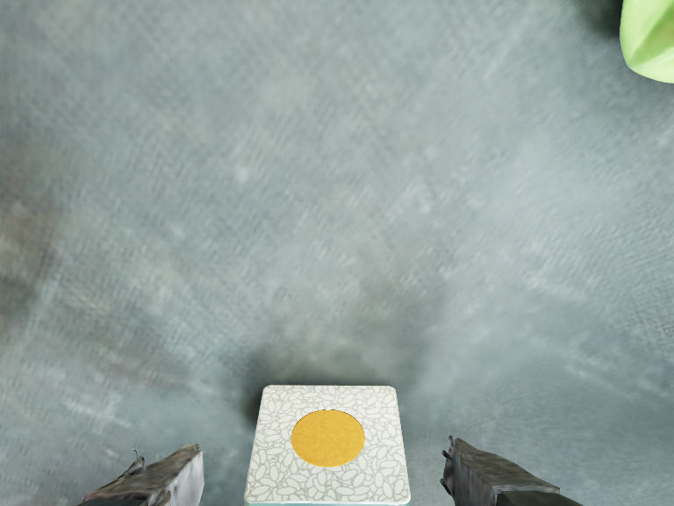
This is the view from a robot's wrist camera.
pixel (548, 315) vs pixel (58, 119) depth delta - 2.4 cm.
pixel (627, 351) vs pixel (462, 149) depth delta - 2.6 cm.
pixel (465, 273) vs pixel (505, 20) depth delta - 2.7 cm.
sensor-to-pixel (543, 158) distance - 11.4 cm.
